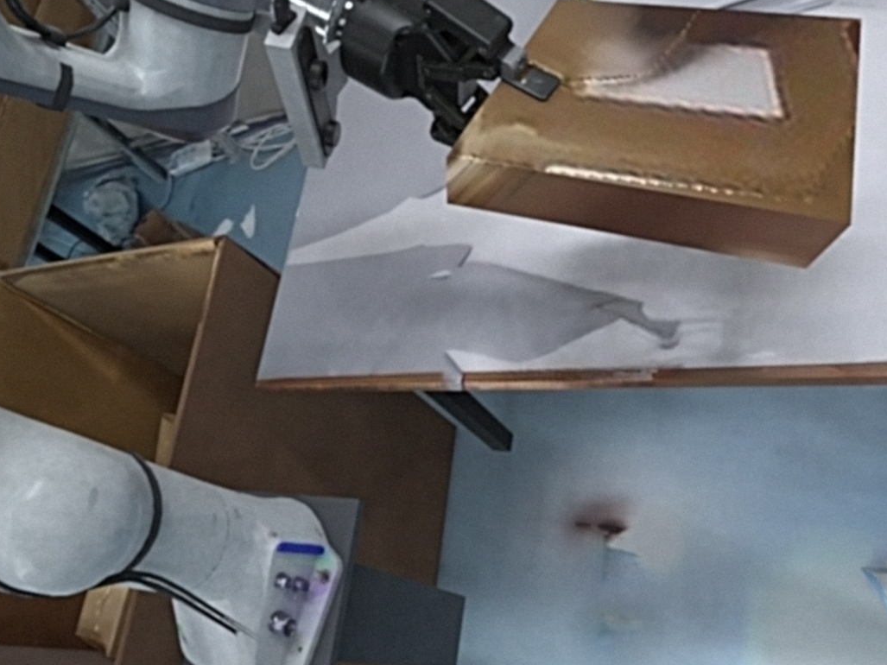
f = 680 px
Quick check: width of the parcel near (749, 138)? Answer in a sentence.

That'd be about 6.4 in.

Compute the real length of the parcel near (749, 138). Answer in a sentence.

I'd say 9.6 in.

